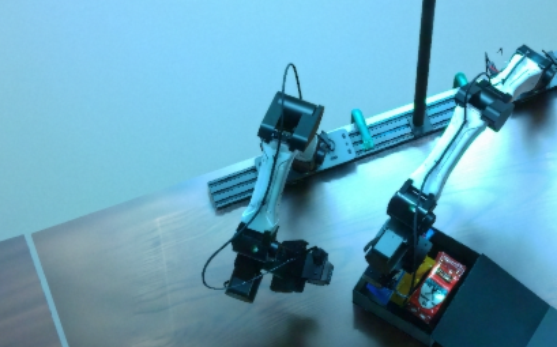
Operator: If I'm looking through this camera, how far away is the red biscuit packet @ column 428, row 312?
A: 1281 centimeters
B: 700 centimeters
C: 383 centimeters
Robot: C
Operator: What distance is there between pixel column 225, row 200 and pixel column 398, row 261?
A: 47 centimeters
B: 29 centimeters
Robot: A
Operator: How far away from the viewer does pixel column 232, row 192 sit?
A: 57 centimeters
B: 109 centimeters
C: 207 centimeters
D: 395 centimeters
Robot: D
